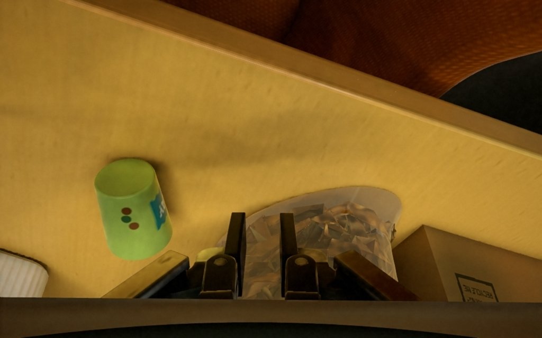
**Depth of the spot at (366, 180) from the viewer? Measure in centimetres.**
Its depth is about 27.9 centimetres.

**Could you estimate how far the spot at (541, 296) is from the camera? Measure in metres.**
Its depth is about 0.319 metres.

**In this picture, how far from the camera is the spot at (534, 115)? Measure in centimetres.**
Around 118.5 centimetres.

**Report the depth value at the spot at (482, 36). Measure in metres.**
It's roughly 0.249 metres from the lens.

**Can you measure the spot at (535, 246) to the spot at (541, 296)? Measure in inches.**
Around 1.6 inches.

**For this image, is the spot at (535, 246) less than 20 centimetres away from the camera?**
no

